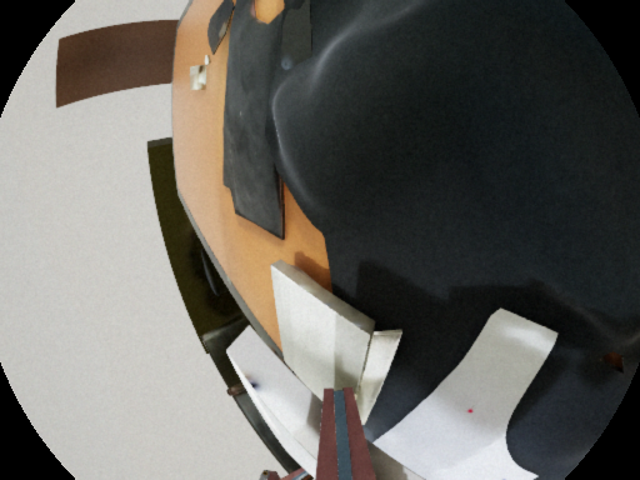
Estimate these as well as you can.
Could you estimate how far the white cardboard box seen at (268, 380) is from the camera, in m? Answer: Roughly 0.111 m from the viewpoint.
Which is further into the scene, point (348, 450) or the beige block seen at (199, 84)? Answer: That's the beige block seen at (199, 84).
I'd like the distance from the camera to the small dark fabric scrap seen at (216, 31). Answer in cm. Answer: The depth is 31.0 cm.
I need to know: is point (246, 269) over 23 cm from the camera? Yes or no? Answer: yes
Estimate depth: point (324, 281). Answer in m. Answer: Its depth is about 0.255 m.
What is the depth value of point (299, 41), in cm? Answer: 17.1 cm or so.
